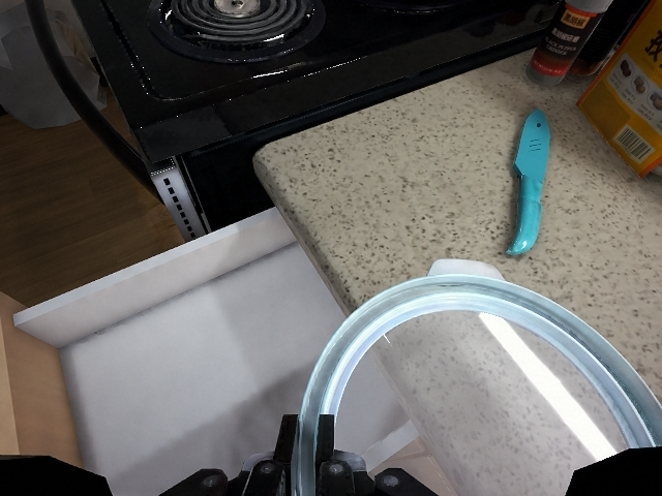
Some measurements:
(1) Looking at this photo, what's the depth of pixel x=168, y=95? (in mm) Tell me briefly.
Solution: Approximately 328 millimetres.
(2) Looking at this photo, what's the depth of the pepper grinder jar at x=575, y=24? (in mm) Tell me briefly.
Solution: Approximately 376 millimetres.
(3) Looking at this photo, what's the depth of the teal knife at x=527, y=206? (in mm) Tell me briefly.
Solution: Approximately 325 millimetres.
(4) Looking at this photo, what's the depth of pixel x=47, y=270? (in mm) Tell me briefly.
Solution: Approximately 1224 millimetres.
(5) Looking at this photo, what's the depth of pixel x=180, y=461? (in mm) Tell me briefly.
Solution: Approximately 332 millimetres.
